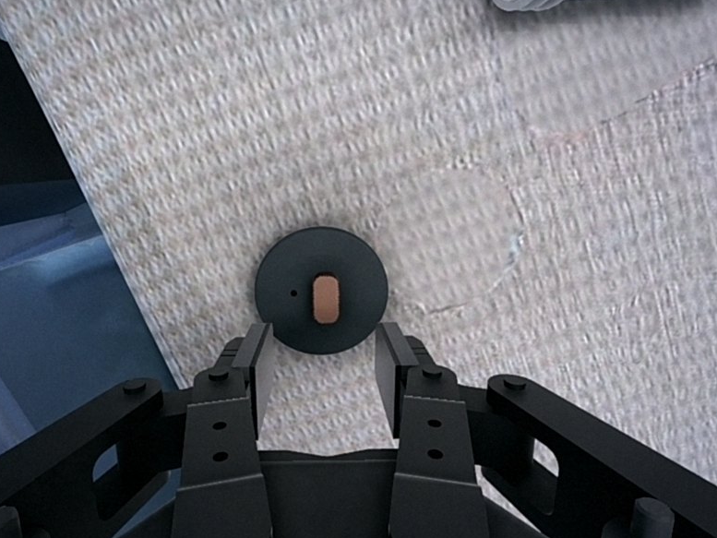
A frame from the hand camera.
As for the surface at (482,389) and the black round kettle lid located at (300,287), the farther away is the black round kettle lid located at (300,287).
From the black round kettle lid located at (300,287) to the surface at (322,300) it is 1.2 centimeters.
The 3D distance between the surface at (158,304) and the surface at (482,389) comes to 15.2 centimeters.
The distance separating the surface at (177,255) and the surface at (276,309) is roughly 5.2 centimeters.
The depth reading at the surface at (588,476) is 8.4 centimeters.
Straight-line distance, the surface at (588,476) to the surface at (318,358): 14.5 centimeters.
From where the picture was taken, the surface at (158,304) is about 20.0 centimeters away.
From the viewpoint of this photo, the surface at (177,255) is 19.6 centimeters away.
